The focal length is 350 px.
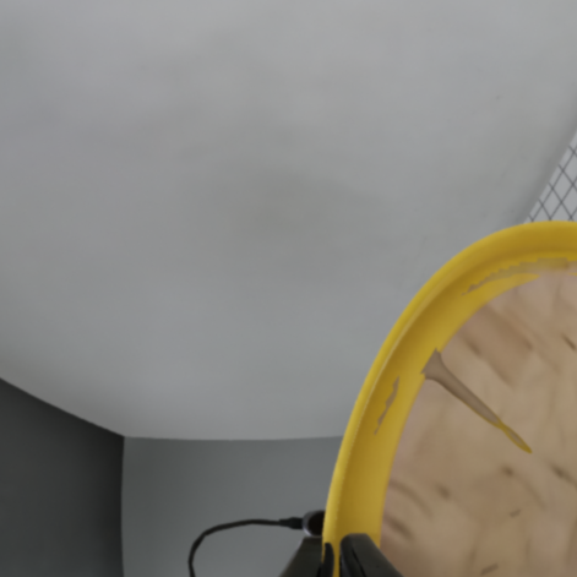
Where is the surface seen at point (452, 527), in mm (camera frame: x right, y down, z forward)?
(42, 62, 68)

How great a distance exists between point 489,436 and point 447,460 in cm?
1.7

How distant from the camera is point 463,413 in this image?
0.280 ft

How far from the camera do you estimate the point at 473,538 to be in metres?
0.066

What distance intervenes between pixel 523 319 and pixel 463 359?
3.2 centimetres

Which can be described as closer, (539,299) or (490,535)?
(490,535)

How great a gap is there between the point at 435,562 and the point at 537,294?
9.9cm

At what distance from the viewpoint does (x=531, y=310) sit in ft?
0.338

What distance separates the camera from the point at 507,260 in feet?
0.361

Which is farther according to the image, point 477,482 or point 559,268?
point 559,268

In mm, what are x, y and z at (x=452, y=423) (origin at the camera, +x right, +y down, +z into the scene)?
(46, 37, 84)

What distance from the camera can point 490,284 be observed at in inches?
4.12

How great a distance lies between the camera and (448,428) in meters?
0.083

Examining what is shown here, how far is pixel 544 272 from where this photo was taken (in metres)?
0.108

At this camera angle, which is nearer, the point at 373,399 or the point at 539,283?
the point at 373,399

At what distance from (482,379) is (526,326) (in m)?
0.030

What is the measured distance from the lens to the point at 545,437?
0.271 feet

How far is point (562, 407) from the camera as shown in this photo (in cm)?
8.7

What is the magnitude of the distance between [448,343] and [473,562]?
66 millimetres

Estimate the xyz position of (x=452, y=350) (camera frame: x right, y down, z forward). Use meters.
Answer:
(0.049, 0.018, 0.094)
